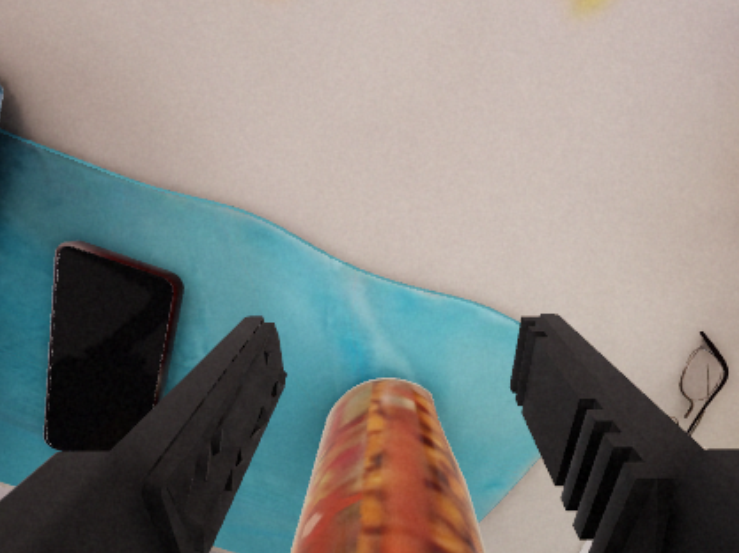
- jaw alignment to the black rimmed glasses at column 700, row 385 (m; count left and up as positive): [-0.238, -0.133]
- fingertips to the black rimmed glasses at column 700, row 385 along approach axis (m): 0.172
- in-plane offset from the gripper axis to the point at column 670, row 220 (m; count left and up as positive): [-0.186, -0.011]
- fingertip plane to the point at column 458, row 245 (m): 0.187
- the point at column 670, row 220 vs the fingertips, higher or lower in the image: higher
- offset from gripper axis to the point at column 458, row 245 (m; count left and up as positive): [-0.042, -0.027]
